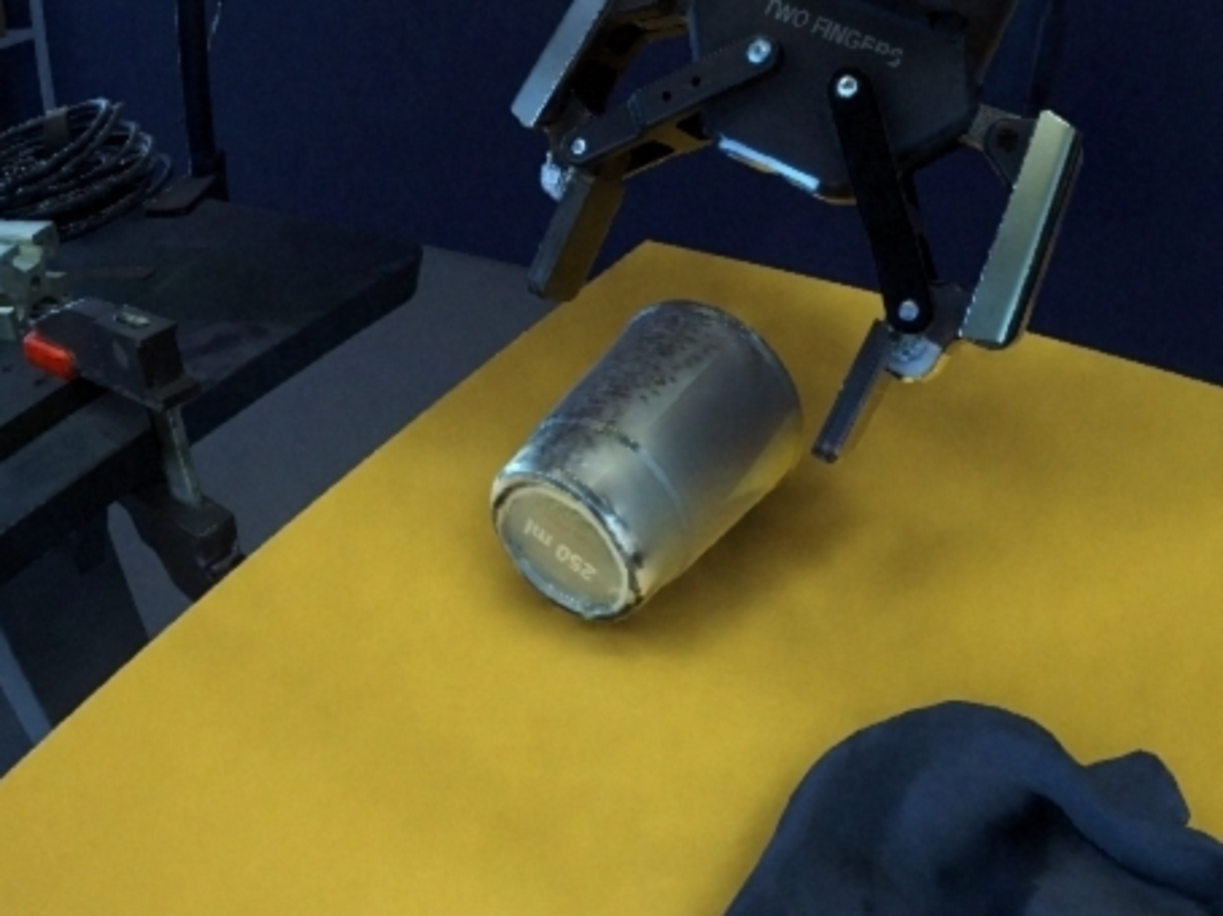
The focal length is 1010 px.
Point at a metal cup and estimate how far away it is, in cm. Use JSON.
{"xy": [647, 513], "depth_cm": 24.0}
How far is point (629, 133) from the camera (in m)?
0.261
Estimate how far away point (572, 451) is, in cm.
24.0
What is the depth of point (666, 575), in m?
0.253
